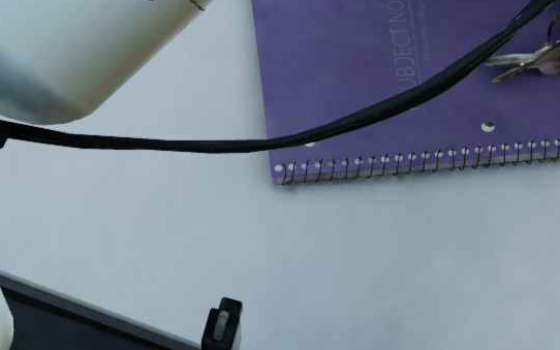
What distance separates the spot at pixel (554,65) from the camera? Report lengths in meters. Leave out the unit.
2.33
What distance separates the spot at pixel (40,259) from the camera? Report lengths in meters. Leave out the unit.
2.28
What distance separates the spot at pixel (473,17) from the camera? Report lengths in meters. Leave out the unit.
2.36
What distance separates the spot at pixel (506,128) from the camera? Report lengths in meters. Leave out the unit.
2.31
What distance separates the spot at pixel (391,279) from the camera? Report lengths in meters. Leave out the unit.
2.26
